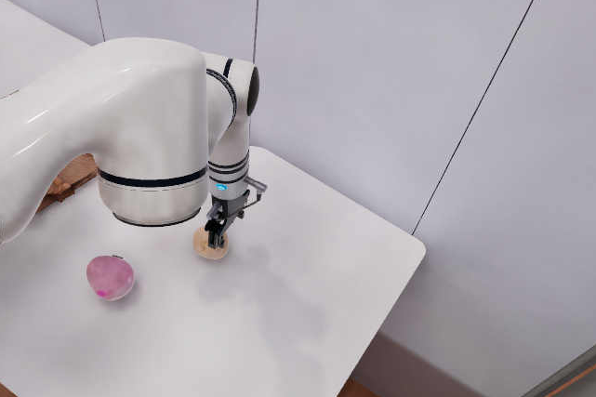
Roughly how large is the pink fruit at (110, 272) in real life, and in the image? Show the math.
Real size: about 6.7 cm
Endpoints: (110, 255), (110, 300)
Size in the image = 300 - 255 = 45 px
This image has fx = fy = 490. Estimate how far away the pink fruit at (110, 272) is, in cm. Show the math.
Depth = focal length * real size / size in the image = 490 * 6.7 / 45 = 73.0 cm
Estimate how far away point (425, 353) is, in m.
1.23
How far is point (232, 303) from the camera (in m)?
0.80
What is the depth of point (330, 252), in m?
0.90
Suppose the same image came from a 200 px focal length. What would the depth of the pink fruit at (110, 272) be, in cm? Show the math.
Depth = focal length * real size / size in the image = 200 * 6.7 / 45 = 29.8 cm
